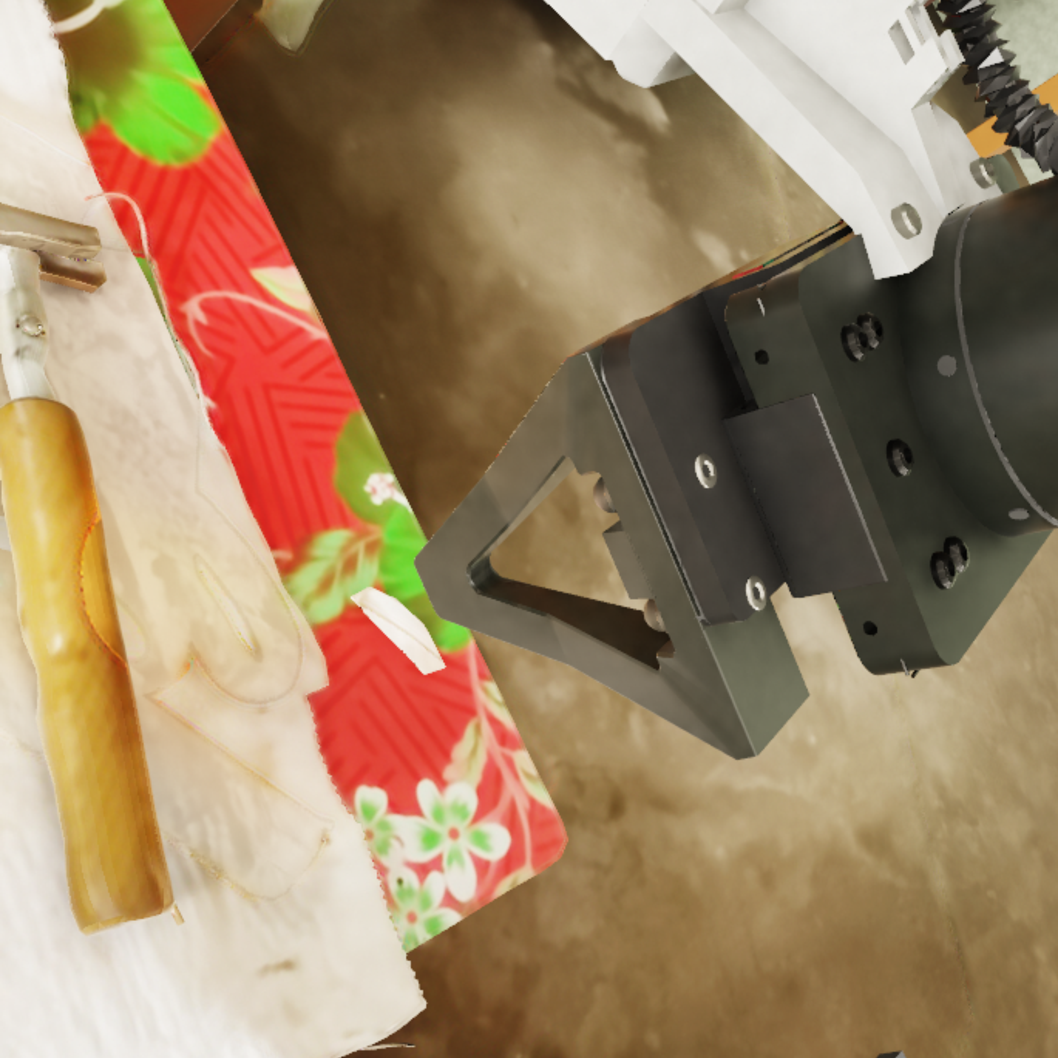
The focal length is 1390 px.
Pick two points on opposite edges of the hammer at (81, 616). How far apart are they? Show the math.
True size ≈ 21.7 cm
Edges: (32, 211), (119, 928)
Size in the image = √((119 − 32)² + (928 − 211)²) = 722 px
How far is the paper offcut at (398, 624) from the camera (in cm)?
50.1
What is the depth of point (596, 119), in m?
1.31
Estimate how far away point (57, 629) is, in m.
0.38
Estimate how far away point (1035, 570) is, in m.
1.53
